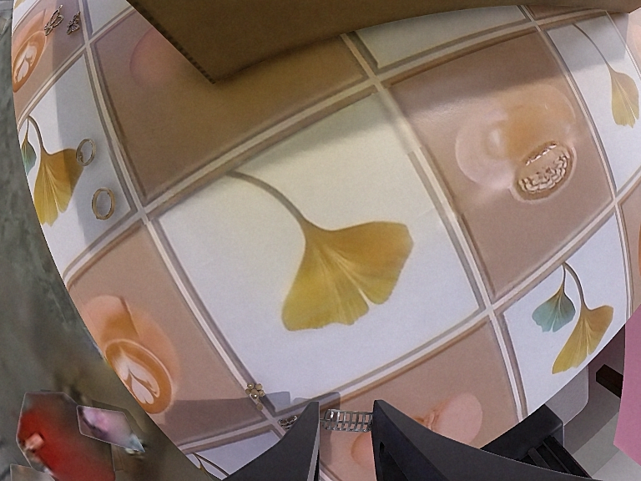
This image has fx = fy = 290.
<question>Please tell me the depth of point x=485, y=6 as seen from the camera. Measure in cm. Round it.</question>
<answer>9 centimeters.</answer>
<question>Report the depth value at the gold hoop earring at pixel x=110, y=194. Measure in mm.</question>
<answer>99 millimeters.</answer>
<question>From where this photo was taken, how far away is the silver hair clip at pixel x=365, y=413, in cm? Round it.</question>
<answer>8 centimeters.</answer>
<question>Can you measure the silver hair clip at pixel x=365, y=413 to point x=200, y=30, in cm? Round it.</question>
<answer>12 centimeters.</answer>
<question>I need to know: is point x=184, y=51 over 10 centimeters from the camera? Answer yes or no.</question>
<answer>No.</answer>
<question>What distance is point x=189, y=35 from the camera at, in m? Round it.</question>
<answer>0.06 meters.</answer>
